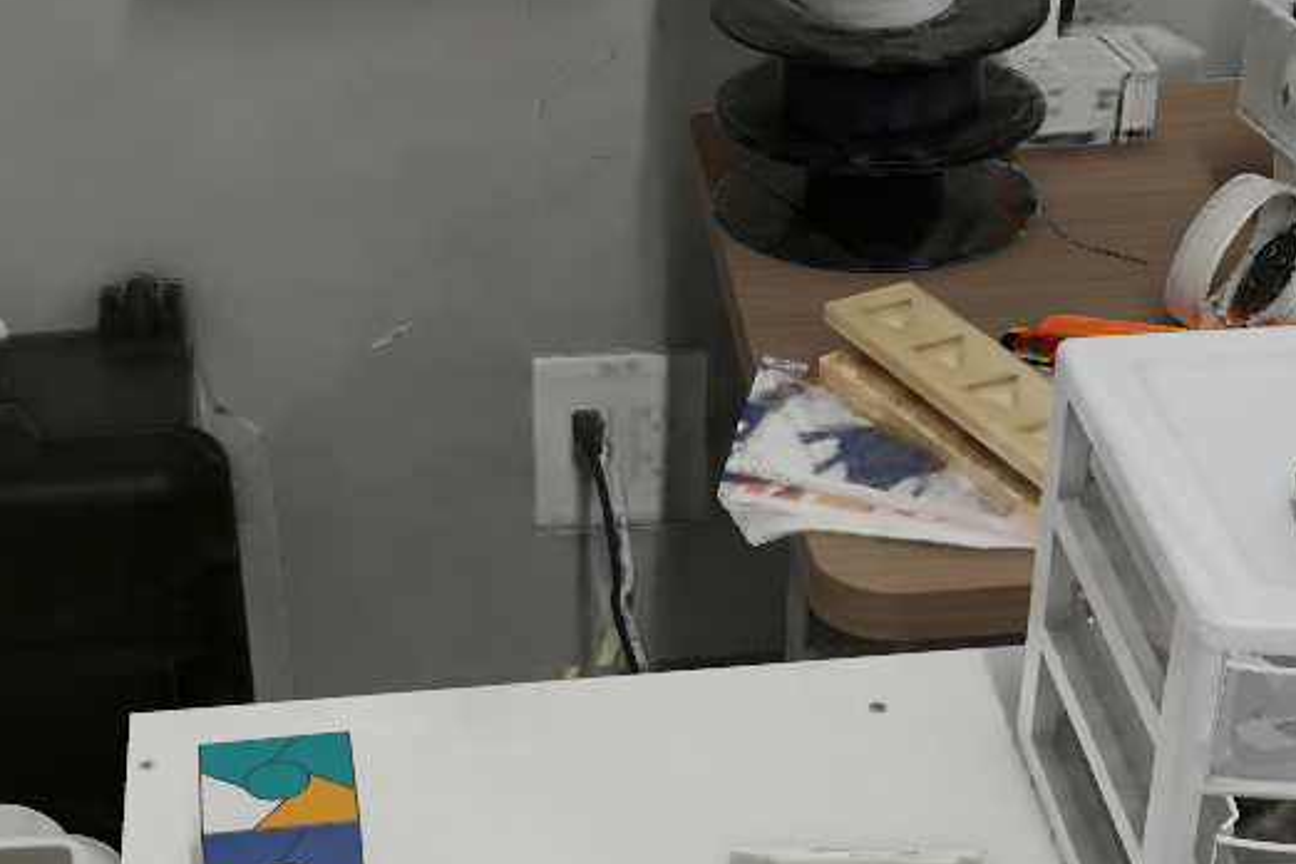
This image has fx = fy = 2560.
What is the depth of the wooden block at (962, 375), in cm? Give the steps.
True size: about 7.1 cm
Edge pixels: (911, 446), (991, 337)
Apparent size = sqrt((991 - 911)^2 + (446 - 337)^2) = 135 px
Distance from the camera = focal length * true size / apparent size = 2560 * 7.1 / 135 = 134.6 cm
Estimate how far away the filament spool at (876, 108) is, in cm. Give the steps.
True size: about 20.2 cm
Edge pixels: (723, 125), (1040, 90)
Apparent size = sqrt((1040 - 723)^2 + (125 - 90)^2) = 319 px
Distance from the camera = focal length * true size / apparent size = 2560 * 20.2 / 319 = 162.1 cm
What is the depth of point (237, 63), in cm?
178.5
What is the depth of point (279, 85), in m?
1.79
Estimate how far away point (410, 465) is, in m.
1.96
